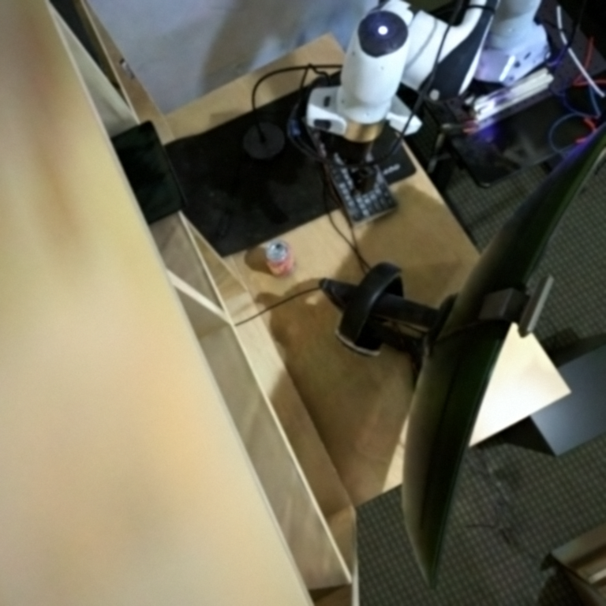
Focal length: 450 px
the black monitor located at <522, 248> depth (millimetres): 624
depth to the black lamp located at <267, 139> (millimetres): 1269
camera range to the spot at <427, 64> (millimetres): 660
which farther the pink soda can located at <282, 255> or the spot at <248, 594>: pink soda can located at <282, 255>
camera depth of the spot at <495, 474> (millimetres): 1723
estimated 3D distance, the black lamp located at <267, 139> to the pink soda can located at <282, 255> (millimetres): 398
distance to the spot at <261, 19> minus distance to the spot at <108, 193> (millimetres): 1176
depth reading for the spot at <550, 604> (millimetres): 1606
